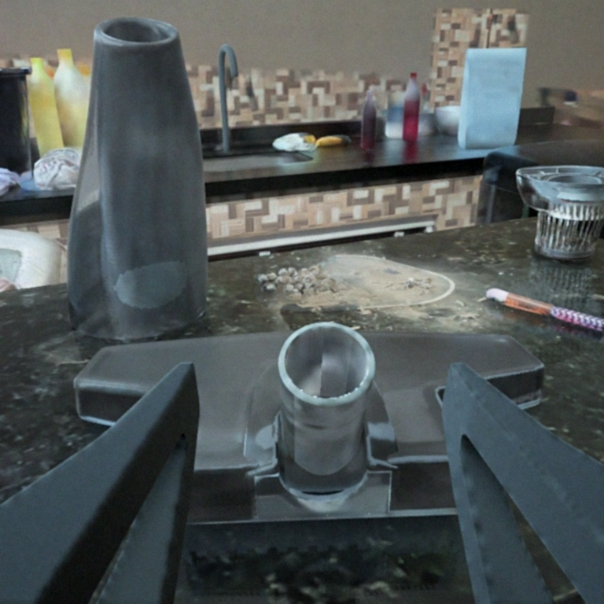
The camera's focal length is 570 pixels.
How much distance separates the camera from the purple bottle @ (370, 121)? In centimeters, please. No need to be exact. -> Around 181 cm
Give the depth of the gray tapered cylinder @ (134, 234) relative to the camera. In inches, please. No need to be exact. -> Around 13 in
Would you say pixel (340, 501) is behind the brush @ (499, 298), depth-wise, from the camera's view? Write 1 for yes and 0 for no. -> 0
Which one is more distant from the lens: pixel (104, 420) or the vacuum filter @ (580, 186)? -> The vacuum filter @ (580, 186)
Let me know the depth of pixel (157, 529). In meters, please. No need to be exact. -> Around 0.10 m
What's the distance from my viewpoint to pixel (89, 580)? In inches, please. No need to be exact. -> Around 3 in
